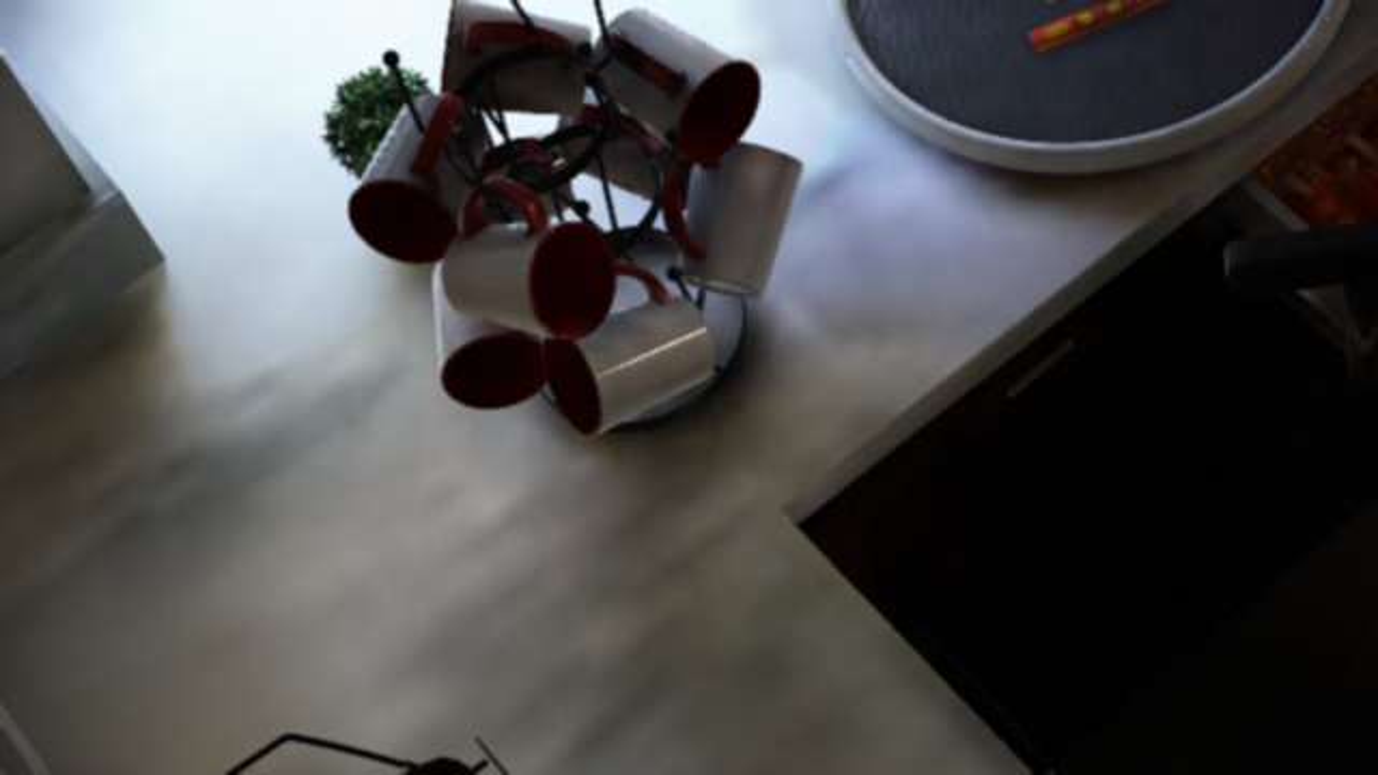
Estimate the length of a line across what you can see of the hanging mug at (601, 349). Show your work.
Physical size ~ 12.9 cm
Edge pixels: (547, 377), (695, 303)
Size in pixels = sqrt((695 - 547)**2 + (377 - 303)**2) = 165 px
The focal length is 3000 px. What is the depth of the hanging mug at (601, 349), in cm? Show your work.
Depth = focal length * physical size / size in pixels = 3000 * 12.9 / 165 = 234.5 cm
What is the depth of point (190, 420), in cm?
255.0
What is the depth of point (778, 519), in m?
2.372
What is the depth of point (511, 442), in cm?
246.6
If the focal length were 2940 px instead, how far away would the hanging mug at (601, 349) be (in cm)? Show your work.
Depth = focal length * physical size / size in pixels = 2940 * 12.9 / 165 = 229.9 cm
